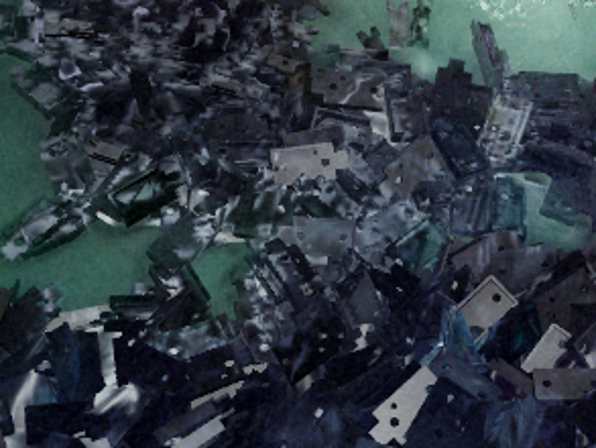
Looking through the camera, the spot at pixel (x=470, y=316) is about 701 mm away.
From the housing near (x=485, y=47) to the spot at pixel (x=55, y=13) it is 229 mm.
The range from the camera to the housing near (x=485, y=47) is 777 mm.
Comparing how far the spot at pixel (x=247, y=387) and the spot at pixel (x=72, y=41) are from the camera, the nearer is the spot at pixel (x=247, y=387).
The spot at pixel (x=153, y=49) has a depth from the camera of 770 mm.
Between the spot at pixel (x=470, y=316) and the spot at pixel (x=247, y=387), the distance is 116 mm.
From the spot at pixel (x=588, y=290) to the spot at pixel (x=72, y=41) it is 298 mm.
The distance from the camera to the spot at pixel (x=411, y=280) is 712 mm.
